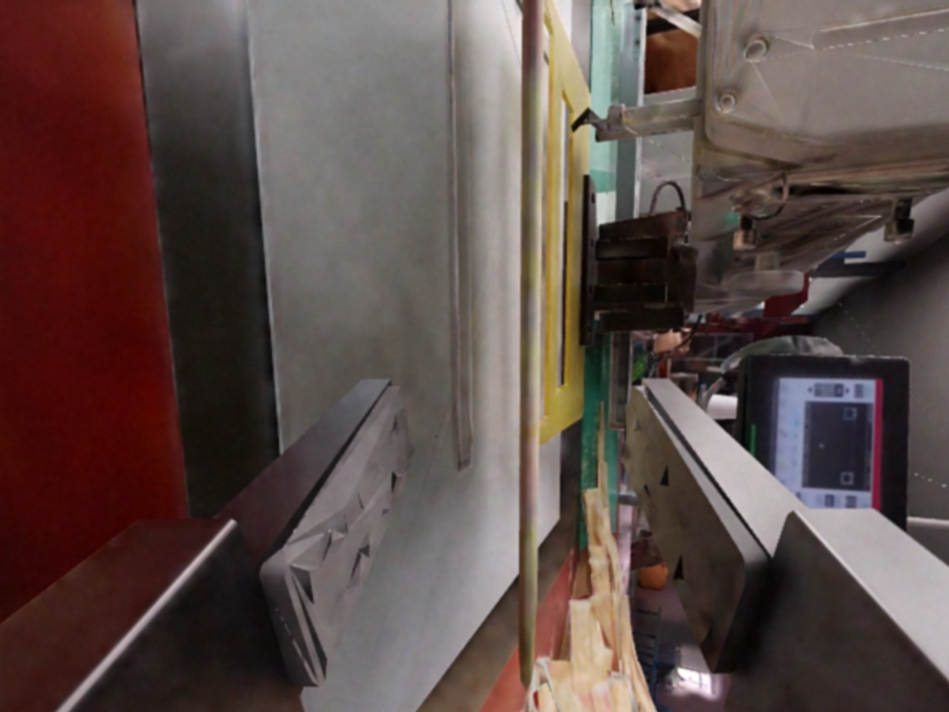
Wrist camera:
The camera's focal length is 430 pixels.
Side offset from my fingertips to the point at (850, 475)? Answer in a sentence.
=> Centering the tool tip on the point at (850, 475) calls for a sideways translation of 30.7 centimeters to the right.
how far forward along the approach axis is the point at (850, 475) relative to the finger tips
Answer in a sentence.
=> For the fingertips to be even with the point at (850, 475), the arm must advance 25.7 centimeters.
How much space is there between your fingertips and the point at (512, 683)? Answer in a sentence.
=> The distance from the fingertips to the point at (512, 683) is 32.3 centimeters.
